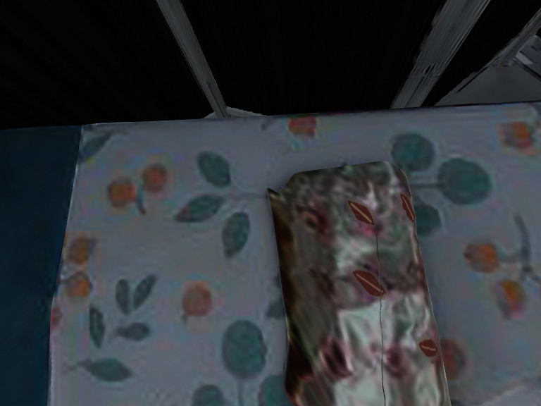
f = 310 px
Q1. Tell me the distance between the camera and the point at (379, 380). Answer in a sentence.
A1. Looking through the camera, the point at (379, 380) is about 16.2 centimeters away.

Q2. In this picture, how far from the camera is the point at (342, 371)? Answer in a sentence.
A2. The point at (342, 371) appears at a camera distance of 16.2 centimeters.

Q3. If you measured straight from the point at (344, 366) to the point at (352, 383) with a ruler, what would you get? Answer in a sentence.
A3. The estimated distance from the point at (352, 383) to the point at (344, 366) is 0.9 centimeters.

